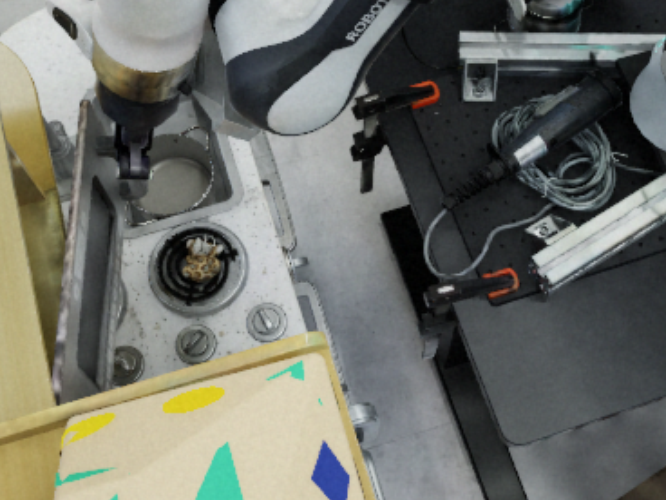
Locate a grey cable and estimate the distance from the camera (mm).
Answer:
(587,138), 1151 mm

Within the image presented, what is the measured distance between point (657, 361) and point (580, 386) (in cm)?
9.3

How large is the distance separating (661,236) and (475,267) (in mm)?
230

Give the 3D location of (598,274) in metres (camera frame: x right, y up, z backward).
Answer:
(0.306, -0.028, -1.116)

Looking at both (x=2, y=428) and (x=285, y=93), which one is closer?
(x=285, y=93)

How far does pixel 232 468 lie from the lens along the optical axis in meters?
0.58

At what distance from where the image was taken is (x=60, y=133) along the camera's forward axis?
4.324 ft

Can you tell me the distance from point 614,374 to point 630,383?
0.02 metres

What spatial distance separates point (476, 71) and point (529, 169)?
0.468 feet

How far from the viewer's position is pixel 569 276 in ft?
3.51

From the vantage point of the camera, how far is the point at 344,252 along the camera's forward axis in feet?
6.25

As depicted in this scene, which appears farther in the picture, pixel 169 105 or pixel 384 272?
pixel 384 272

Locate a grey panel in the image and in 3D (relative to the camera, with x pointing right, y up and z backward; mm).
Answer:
(82, 336), at (-235, -81, -905)

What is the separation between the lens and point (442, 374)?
176.5cm

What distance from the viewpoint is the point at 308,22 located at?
66.9 centimetres

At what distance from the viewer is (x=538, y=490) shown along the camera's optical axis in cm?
171.4

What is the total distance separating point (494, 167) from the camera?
111.9cm

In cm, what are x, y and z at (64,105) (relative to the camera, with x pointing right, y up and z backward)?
(-38.8, 20.8, -139.6)

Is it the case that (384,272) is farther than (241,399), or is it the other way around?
(384,272)

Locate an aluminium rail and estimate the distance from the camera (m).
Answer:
(643, 211), 1.102 m

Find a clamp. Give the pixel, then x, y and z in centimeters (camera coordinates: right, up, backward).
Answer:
[390, 98], at (6.9, 18.4, -117.6)
